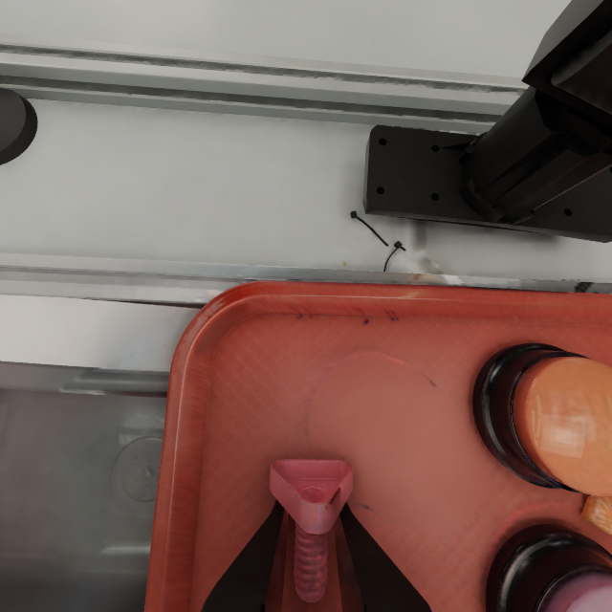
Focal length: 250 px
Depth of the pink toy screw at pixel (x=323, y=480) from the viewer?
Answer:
roughly 15.0 cm
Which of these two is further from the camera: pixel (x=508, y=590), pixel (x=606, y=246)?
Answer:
pixel (x=606, y=246)
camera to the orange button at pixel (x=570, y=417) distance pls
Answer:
roughly 12.8 cm
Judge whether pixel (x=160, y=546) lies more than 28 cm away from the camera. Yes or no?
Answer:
no
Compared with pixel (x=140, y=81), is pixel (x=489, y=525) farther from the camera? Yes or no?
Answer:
no
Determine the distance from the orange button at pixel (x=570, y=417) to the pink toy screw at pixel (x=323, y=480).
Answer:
roughly 13.7 cm
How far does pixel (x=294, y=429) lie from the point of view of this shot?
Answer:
roughly 15.7 cm
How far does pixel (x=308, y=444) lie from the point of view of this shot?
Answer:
roughly 15.6 cm
